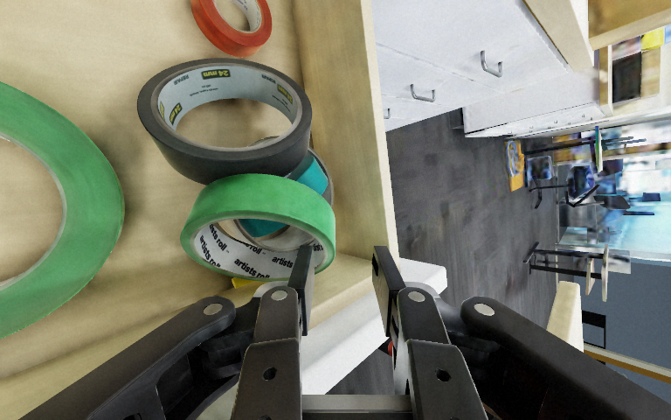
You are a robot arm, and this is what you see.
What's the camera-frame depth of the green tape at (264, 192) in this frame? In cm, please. 11.7 centimetres
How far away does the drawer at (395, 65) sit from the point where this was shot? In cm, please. 42.1 centimetres
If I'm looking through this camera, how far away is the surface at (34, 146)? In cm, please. 10.6 centimetres
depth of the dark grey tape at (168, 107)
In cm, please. 14.0 centimetres
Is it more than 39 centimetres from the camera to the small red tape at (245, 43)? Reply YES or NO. NO
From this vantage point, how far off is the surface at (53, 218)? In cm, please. 12.7 centimetres
